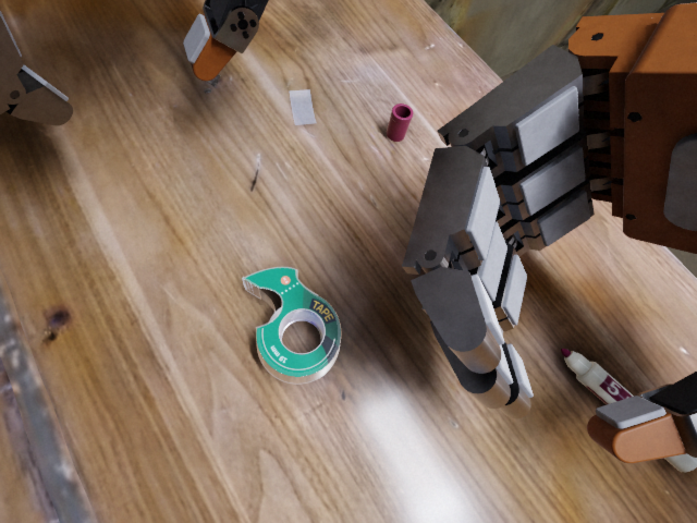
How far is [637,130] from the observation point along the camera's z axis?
0.17 metres

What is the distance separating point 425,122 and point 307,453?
0.972 ft

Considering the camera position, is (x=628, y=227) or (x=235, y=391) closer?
(x=628, y=227)

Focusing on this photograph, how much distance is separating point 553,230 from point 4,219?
14.59 inches

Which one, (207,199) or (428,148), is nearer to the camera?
(207,199)

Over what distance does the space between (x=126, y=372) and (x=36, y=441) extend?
0.06 meters

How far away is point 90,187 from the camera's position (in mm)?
309

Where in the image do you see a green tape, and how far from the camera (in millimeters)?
(289, 367), 248 millimeters

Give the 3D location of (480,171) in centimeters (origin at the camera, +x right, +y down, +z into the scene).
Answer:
(5.6, -3.8, 17.0)

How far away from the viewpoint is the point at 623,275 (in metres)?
0.33

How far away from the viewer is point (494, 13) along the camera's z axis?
4.401 ft

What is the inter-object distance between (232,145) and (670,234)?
0.31m

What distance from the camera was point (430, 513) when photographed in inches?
9.66

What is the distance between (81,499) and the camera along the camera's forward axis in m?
0.23

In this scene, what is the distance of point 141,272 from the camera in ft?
0.94

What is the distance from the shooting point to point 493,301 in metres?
0.22

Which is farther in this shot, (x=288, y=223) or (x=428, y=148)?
(x=428, y=148)

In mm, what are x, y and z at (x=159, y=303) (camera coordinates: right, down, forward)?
(-130, 29, 279)
